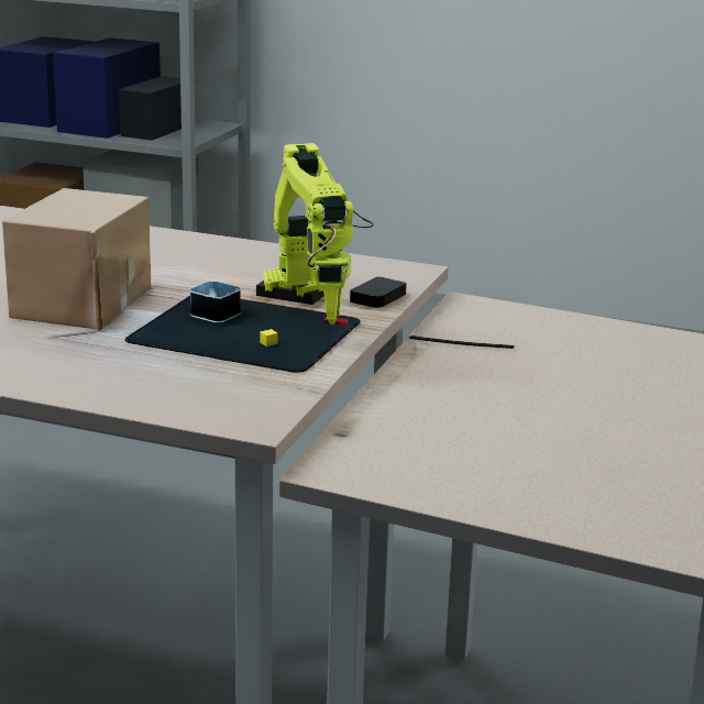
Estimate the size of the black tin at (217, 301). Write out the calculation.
Real size ≈ 7.7 cm
Edges: (190, 301), (240, 301)
Size in the image = 240 − 190 = 50 px
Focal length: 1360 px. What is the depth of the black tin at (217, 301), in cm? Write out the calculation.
Depth = focal length × real size ÷ size in the image = 1360 × 7.7 ÷ 50 = 209.4 cm
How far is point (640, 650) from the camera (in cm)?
259.5
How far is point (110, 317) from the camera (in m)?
2.077
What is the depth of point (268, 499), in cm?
182.0
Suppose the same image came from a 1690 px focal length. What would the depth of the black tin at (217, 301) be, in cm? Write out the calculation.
Depth = focal length × real size ÷ size in the image = 1690 × 7.7 ÷ 50 = 260.3 cm
